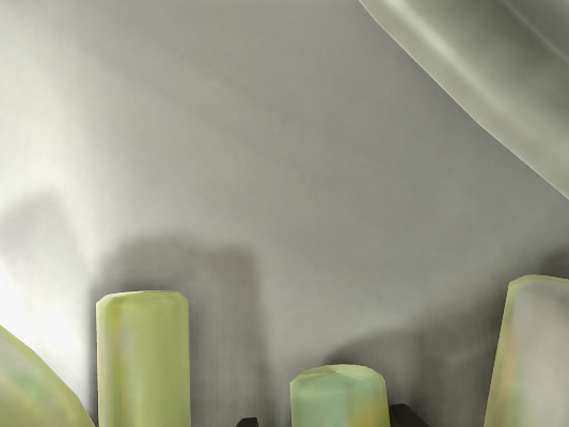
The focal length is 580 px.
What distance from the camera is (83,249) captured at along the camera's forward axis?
0.120m

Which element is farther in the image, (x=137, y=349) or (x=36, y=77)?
(x=36, y=77)

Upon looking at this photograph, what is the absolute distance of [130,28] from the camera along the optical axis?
0.114 m

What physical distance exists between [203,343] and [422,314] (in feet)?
0.142

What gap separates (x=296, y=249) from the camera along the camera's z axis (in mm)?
111

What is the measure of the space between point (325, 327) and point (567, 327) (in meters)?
0.044

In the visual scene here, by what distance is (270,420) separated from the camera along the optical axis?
0.114 m

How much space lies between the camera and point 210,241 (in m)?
0.114

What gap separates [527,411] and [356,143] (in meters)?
0.052

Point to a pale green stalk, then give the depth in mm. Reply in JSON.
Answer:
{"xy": [130, 386], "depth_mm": 99}

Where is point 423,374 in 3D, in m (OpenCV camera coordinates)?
(0.026, 0.030, 0.107)

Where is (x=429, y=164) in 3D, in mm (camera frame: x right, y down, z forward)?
(26, -9, 105)

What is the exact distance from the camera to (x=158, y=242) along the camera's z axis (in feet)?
0.382

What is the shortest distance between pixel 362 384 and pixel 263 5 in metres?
0.070

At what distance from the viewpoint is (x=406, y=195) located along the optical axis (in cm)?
10.6

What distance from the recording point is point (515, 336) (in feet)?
0.286
